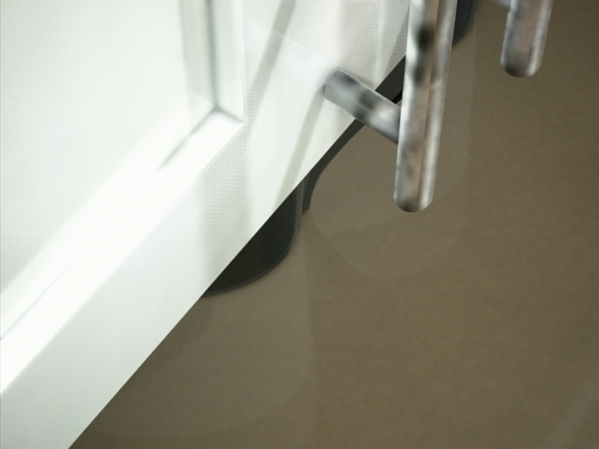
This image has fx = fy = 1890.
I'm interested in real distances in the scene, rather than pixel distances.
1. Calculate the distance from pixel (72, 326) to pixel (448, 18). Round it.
4 inches.
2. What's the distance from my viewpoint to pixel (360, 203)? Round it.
40 inches.
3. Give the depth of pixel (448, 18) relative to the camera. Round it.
16 inches.
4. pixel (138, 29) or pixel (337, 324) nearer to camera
Pixel (138, 29).
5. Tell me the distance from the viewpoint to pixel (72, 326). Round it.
17 inches.
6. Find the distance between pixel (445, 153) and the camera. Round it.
41 inches.
